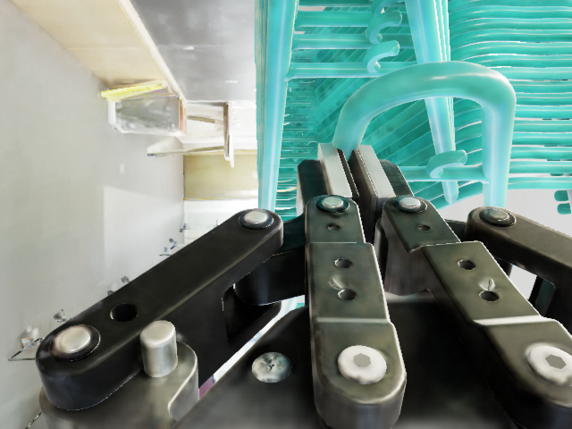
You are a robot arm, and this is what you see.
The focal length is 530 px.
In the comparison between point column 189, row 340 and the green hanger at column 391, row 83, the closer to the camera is point column 189, row 340.
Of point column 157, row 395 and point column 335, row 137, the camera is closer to point column 157, row 395.
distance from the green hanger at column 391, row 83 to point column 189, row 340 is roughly 8 centimeters
